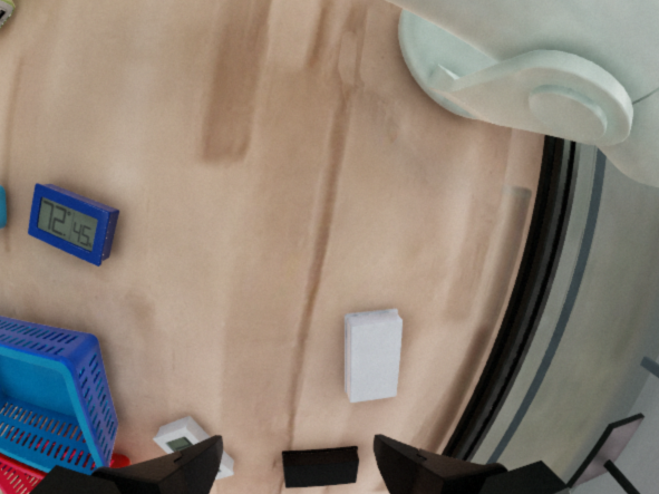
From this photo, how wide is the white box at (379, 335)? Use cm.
3.3 centimeters
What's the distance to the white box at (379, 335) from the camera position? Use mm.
179 millimeters
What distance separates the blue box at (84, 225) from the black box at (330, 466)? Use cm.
22.7 centimeters
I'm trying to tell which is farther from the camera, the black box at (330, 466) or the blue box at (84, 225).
the black box
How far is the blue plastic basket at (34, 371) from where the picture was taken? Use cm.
19.9 centimeters
